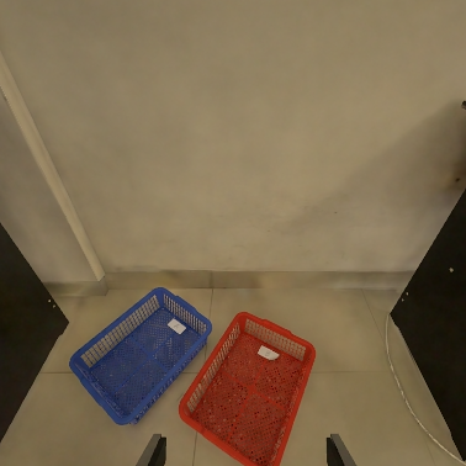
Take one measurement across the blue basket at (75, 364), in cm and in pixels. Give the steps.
Actual size ≈ 26.6 cm
Edge pixels: (112, 321), (173, 382)
Apparent size = √((173 − 112)² + (382 − 321)²) = 86 px
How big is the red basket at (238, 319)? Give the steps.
Actual size ≈ 34.1 cm
Edge pixels: (220, 448), (293, 335)
Apparent size = √((293 − 220)² + (448 − 335)²) = 135 px
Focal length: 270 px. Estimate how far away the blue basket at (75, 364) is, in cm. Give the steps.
Depth = focal length × actual size / apparent size = 270 × 26.6 / 86 = 83.5 cm
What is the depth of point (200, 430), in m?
0.640
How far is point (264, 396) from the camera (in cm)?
77.8
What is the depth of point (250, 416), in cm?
74.0
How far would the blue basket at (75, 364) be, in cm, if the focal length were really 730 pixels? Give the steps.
Depth = focal length × actual size / apparent size = 730 × 26.6 / 86 = 225.8 cm
